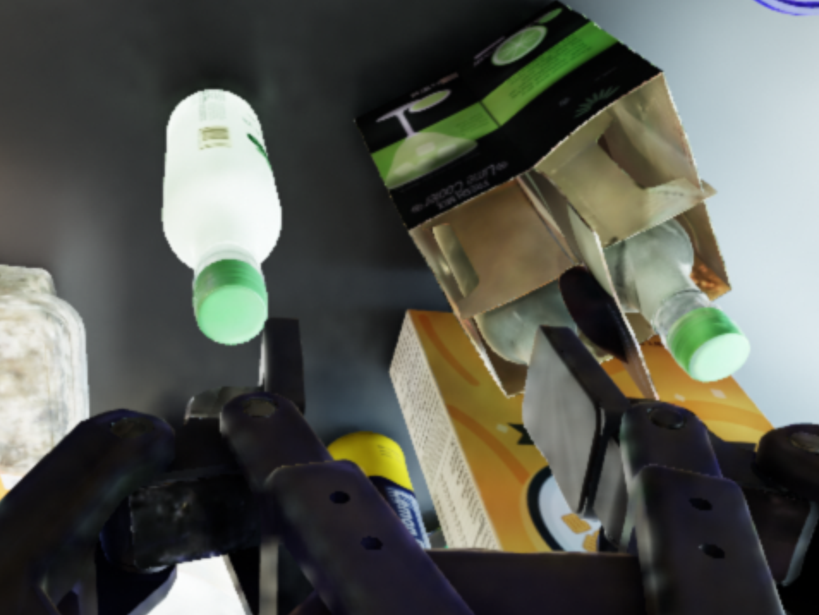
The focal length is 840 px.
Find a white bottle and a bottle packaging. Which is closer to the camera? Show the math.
White bottle: at (225, 205), depth ≈ 32.2 cm
Bottle packaging: at (505, 121), depth ≈ 36.0 cm
Depths: 32.2 < 36.0
Closer to the camera: white bottle
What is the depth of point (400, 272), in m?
0.482
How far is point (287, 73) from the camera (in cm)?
41.0
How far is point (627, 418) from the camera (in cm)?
12.7
